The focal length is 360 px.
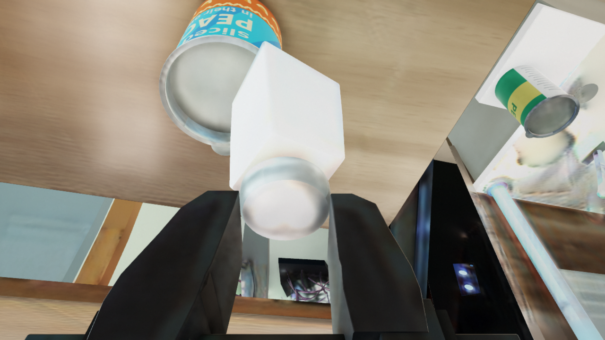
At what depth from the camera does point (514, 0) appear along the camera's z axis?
0.24 meters

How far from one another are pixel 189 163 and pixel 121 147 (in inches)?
2.26

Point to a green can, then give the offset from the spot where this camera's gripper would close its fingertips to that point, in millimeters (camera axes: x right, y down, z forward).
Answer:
(537, 102), offset (276, -93, 303)

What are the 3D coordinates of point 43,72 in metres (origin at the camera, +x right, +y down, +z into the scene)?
(-0.188, -0.071, 0.258)

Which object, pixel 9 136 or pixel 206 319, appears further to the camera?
pixel 9 136

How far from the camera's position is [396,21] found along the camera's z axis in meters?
0.25

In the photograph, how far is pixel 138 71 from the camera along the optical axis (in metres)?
0.26

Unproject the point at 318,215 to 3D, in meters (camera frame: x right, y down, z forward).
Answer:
(0.005, 0.013, 0.100)

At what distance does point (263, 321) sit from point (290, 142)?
0.26 metres

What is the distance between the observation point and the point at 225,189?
1.135ft

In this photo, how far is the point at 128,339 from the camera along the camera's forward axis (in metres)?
0.06

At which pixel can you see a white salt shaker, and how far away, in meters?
(288, 120), 0.107 meters

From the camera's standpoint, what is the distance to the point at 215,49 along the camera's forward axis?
0.18 metres

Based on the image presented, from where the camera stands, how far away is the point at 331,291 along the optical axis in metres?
0.10

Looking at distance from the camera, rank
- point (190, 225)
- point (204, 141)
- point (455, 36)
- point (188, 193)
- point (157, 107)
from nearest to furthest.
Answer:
point (190, 225) < point (204, 141) < point (455, 36) < point (157, 107) < point (188, 193)

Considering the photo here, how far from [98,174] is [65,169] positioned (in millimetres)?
27

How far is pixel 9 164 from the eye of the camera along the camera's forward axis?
0.31 m

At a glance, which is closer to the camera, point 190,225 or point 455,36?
point 190,225

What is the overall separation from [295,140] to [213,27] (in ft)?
0.37
